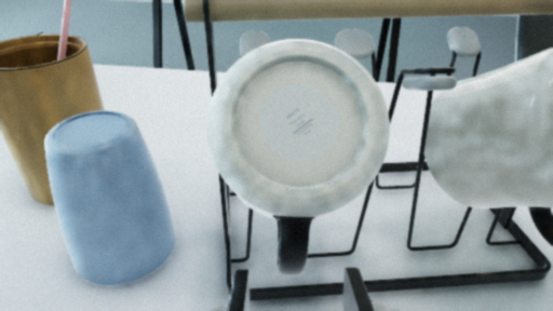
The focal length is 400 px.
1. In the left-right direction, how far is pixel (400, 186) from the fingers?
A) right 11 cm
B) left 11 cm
A
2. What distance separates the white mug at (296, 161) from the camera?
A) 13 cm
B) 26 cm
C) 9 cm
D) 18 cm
D
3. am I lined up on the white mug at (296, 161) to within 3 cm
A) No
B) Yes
A
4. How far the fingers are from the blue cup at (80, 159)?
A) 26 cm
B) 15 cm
B
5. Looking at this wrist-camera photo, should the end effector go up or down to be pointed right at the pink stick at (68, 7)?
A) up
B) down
A
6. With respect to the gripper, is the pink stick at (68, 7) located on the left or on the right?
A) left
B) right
A
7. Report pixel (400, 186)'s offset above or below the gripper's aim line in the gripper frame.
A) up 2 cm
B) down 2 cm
B
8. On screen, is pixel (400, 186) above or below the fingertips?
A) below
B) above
B
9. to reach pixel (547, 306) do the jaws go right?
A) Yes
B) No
A
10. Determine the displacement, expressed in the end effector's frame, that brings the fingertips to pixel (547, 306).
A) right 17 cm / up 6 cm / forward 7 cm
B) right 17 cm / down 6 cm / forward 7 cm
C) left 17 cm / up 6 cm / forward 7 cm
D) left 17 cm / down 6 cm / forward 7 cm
B
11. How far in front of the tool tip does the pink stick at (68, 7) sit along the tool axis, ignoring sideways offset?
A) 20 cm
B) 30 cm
A
